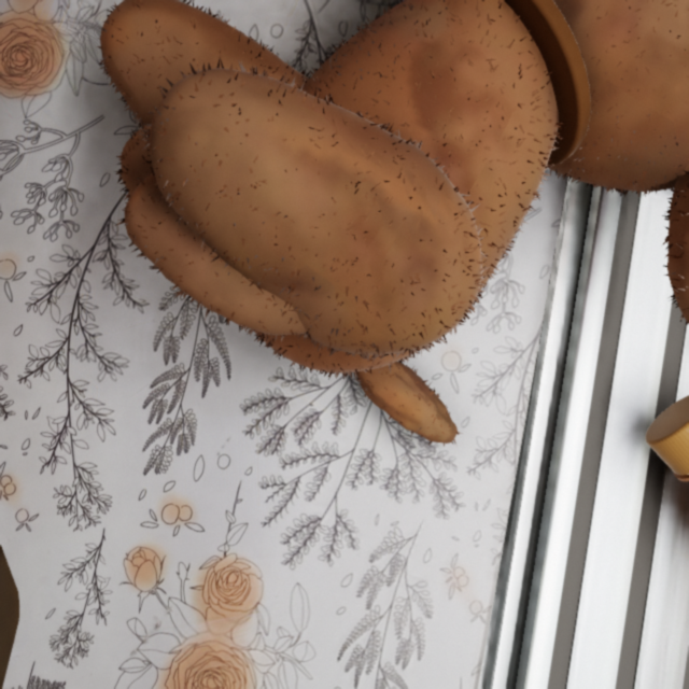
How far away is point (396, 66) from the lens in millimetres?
228

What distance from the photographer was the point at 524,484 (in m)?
0.334

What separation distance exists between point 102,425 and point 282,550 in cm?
9.7

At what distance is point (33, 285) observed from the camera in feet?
1.040

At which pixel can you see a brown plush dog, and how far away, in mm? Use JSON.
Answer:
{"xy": [385, 193], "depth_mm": 191}

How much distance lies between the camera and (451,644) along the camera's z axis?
0.312 m

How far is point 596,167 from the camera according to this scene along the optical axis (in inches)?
10.30

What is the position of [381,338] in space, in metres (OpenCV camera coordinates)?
(0.011, -0.002, 0.214)

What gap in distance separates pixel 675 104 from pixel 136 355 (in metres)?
0.234

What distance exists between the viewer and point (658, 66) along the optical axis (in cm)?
22.8

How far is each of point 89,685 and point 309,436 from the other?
0.143m

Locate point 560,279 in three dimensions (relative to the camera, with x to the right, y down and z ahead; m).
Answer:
(0.103, -0.031, 0.340)

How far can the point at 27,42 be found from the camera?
323mm

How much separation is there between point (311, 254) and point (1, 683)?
123 mm

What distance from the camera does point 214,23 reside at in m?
0.247
